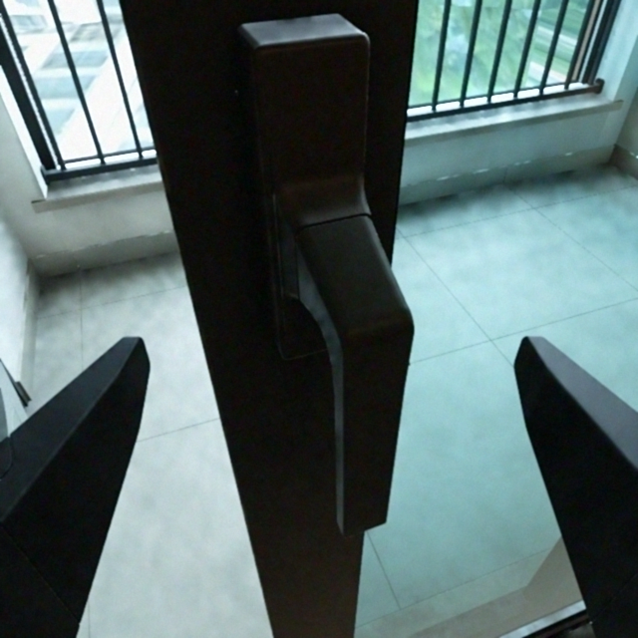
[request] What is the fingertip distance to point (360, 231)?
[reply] It's 38 millimetres.
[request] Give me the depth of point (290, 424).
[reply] Roughly 253 millimetres from the viewpoint.
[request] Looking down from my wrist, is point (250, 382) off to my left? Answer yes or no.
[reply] Yes.
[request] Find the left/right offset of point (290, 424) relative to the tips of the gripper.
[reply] 17 millimetres to the left.
